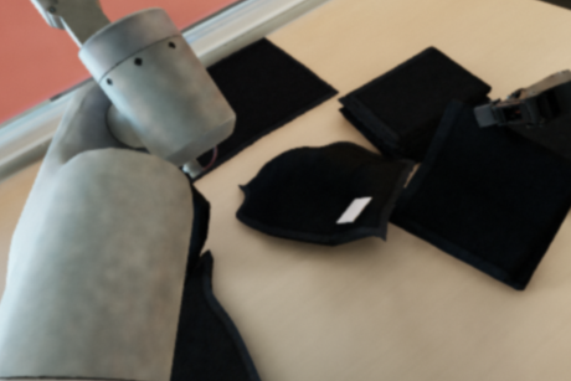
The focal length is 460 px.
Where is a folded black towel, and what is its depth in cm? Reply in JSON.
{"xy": [514, 185], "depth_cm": 45.4}
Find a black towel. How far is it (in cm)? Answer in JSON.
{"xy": [301, 196], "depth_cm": 59.4}
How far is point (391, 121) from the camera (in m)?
0.647
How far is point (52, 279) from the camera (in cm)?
19.1
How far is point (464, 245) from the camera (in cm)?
48.6
